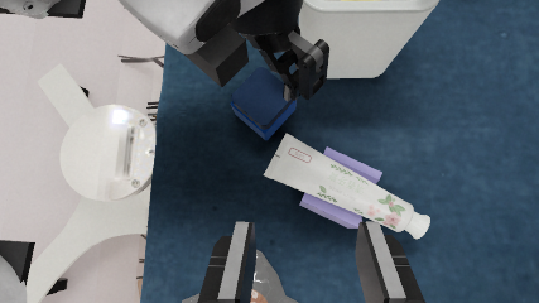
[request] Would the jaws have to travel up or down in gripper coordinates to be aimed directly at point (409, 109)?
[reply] down
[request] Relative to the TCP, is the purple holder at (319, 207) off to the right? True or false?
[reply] true
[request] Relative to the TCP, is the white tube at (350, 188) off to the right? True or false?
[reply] true
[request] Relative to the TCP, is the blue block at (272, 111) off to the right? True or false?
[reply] false
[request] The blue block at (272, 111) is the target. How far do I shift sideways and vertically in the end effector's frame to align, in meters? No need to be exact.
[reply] 0.03 m left, 0.06 m down
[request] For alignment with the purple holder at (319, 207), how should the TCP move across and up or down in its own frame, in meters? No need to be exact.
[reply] 0.03 m right, 0.14 m down
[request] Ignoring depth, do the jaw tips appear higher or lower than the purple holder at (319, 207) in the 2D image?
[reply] lower
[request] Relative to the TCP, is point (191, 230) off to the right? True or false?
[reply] false
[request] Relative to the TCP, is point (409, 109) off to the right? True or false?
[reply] true
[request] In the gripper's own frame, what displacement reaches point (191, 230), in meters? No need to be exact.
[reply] 0.14 m left, 0.21 m down, 0.24 m forward
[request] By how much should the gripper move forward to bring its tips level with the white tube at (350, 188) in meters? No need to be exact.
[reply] 0.21 m
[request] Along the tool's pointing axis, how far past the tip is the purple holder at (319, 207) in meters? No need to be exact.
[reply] 0.21 m
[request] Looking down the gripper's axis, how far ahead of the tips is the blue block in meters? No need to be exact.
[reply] 0.30 m
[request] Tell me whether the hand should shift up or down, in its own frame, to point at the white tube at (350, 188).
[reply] down
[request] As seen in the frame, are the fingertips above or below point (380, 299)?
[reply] above
